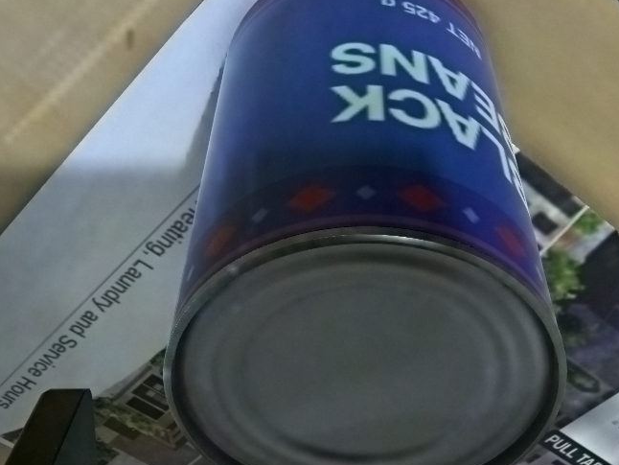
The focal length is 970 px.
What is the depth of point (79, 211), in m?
0.30
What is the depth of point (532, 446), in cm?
18.6
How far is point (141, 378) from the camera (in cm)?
34.1
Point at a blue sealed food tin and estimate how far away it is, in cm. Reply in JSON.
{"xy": [310, 288], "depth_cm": 16.7}
